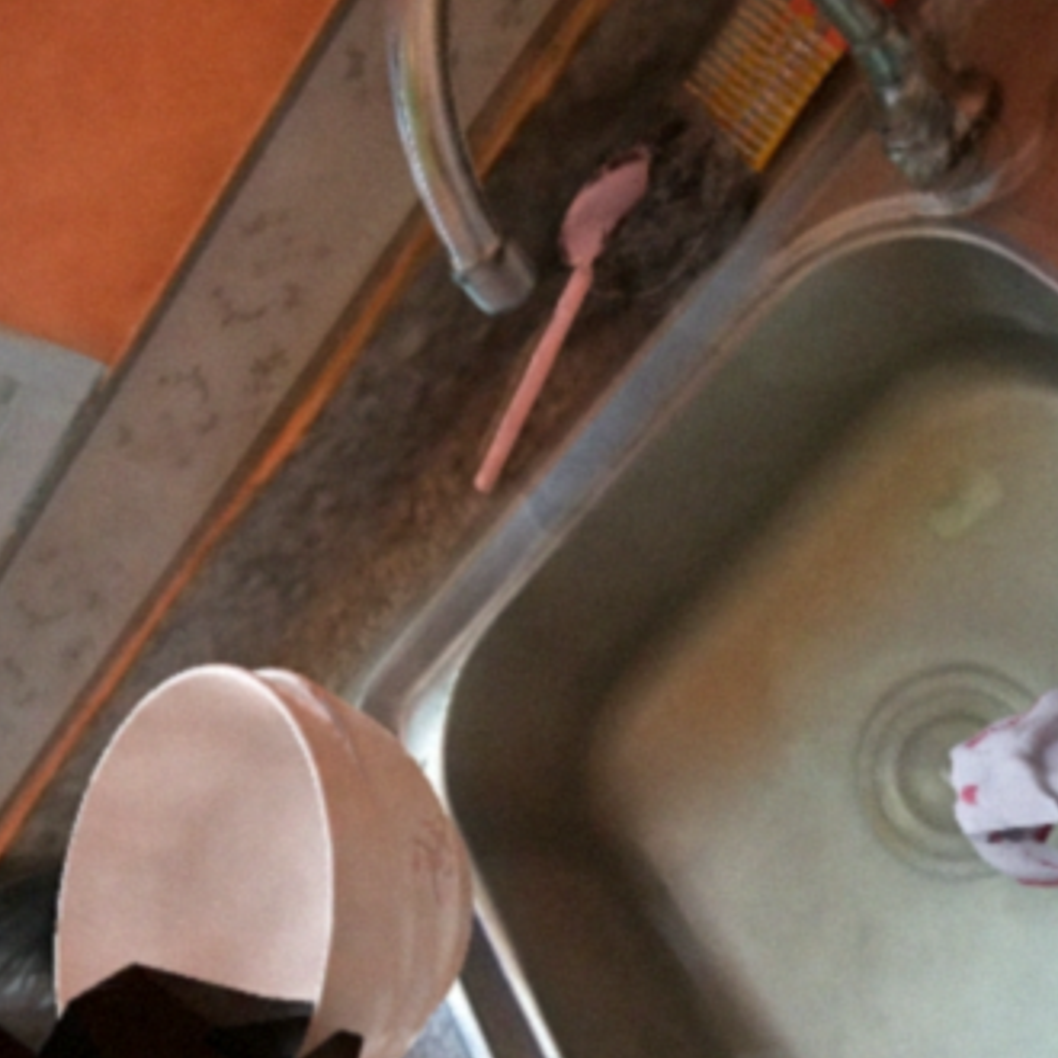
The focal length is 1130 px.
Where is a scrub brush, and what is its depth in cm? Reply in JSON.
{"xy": [803, 88], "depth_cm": 52.9}
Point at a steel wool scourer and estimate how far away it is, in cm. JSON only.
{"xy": [633, 258], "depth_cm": 54.7}
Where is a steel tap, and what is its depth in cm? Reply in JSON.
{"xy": [501, 270], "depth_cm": 34.9}
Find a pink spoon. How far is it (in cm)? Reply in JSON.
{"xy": [585, 219], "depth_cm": 55.2}
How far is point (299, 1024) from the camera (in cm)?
22.4
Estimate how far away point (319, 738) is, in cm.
25.0
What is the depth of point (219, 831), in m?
0.321
